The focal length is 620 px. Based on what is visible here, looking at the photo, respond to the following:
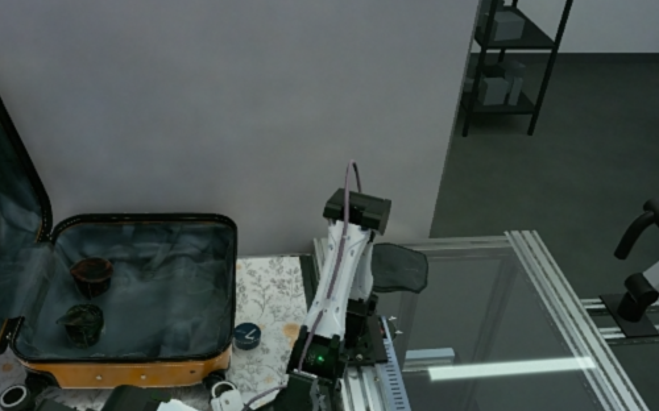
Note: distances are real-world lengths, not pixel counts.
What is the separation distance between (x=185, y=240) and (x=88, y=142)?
0.304 meters

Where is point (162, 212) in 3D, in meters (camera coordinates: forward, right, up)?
(1.475, -0.399, -0.017)

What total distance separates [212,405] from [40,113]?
763 mm

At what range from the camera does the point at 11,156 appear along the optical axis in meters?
1.273

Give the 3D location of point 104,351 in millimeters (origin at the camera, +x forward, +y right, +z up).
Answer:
(1226, -448, -290)

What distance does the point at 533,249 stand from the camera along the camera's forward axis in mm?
1612

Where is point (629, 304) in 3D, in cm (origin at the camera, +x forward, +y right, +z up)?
(139.7, 66.8, -22.2)

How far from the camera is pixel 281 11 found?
48.13 inches

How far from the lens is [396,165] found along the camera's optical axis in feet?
4.875

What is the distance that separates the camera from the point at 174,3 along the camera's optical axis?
3.885ft

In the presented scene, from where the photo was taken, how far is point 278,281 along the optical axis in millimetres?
1454

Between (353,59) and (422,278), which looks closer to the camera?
(353,59)

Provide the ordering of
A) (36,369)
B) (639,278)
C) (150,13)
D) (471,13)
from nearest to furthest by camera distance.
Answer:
(36,369), (150,13), (471,13), (639,278)

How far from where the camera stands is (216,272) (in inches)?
55.72

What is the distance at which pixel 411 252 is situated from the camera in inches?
60.15

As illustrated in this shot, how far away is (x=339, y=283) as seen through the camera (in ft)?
3.136

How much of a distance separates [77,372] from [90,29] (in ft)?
2.129

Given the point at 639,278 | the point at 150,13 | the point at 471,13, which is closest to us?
the point at 150,13

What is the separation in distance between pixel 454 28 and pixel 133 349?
3.046 ft

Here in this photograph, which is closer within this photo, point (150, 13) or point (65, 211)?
point (150, 13)

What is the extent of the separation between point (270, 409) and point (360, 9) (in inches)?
30.68

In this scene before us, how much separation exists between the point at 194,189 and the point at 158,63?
0.318m

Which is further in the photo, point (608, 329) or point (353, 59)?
point (608, 329)
